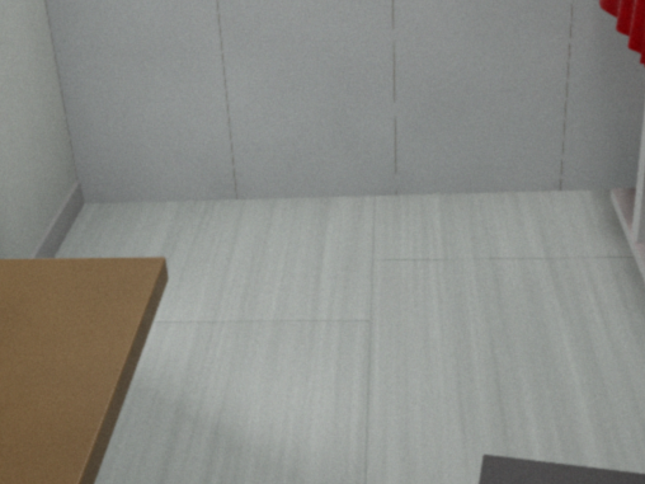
[request] Does the surface at (381, 263) sit beyond the 1m mark from the camera?
[reply] Yes
[request] Of the surface at (644, 139) and the surface at (263, 409), which sits deeper in the scene?
[reply] surface at (644, 139)
[request] I need to know which is nearer the camera, the surface at (639, 316) or the surface at (227, 219).
[reply] surface at (639, 316)
[request] What distance is the surface at (45, 250) from the camera at? Answer in m.
[reply] 2.50
[request] How far away does the surface at (20, 40) sit from the point where this was shot? Answer in m.
[reply] 2.38
[request] Length of the straight line joining the surface at (263, 409) and the surface at (227, 219)? Answer in m.
[reply] 0.80
[request] how far the surface at (381, 263) from the surface at (644, 139)
Answer in m.
[reply] 0.65
